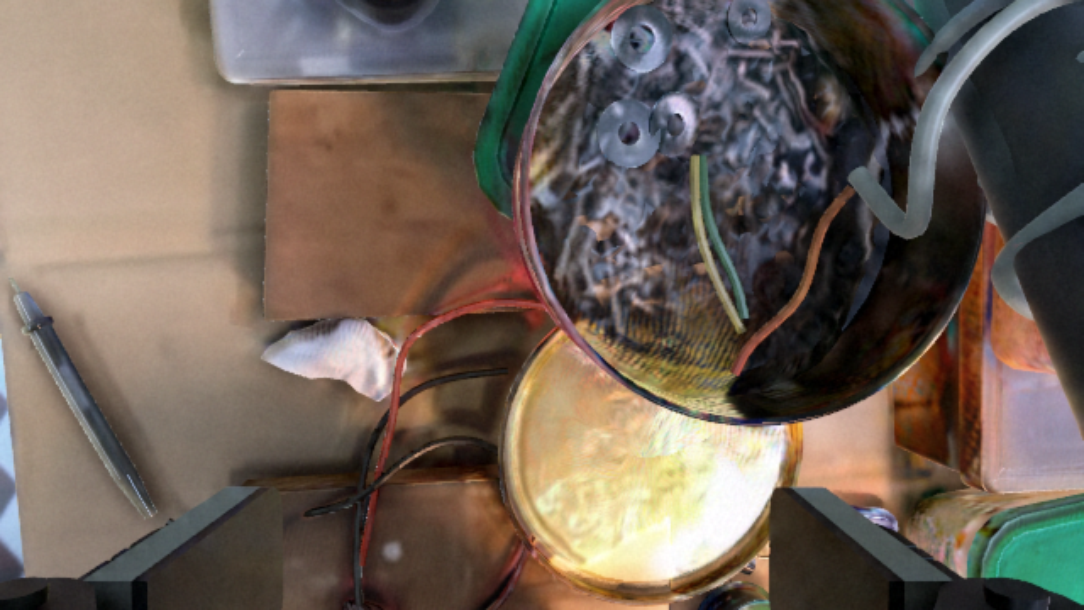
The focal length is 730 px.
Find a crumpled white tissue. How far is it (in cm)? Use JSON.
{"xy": [365, 368], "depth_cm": 32.1}
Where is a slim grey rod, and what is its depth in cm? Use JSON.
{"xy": [56, 363], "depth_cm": 32.1}
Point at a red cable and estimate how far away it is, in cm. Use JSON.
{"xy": [395, 380], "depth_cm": 32.0}
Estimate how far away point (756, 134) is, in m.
0.240
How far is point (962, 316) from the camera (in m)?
0.332
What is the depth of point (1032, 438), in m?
0.330
